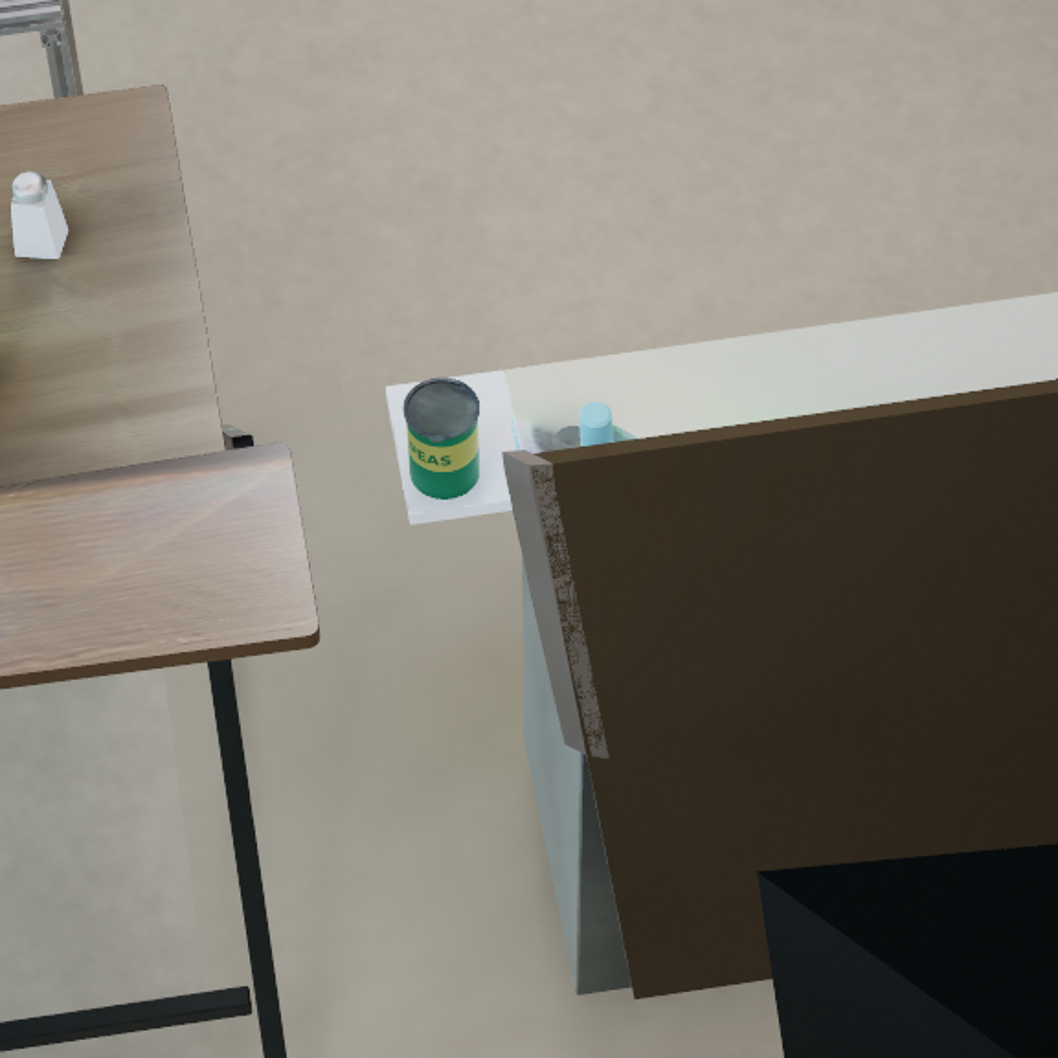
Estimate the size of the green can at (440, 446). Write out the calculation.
Actual span ≈ 9.9 cm
Opposite edges: (440, 378), (440, 499)
Span in the image = 499 − 378 = 121 px
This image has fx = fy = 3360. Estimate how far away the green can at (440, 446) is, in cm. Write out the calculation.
Depth = focal length × actual span ÷ span in the image = 3360 × 9.9 ÷ 121 = 274.9 cm
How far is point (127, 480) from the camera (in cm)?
236.4
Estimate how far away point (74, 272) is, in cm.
260.9
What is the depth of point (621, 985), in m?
3.021
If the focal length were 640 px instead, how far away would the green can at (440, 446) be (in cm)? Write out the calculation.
Depth = focal length × actual span ÷ span in the image = 640 × 9.9 ÷ 121 = 52.4 cm
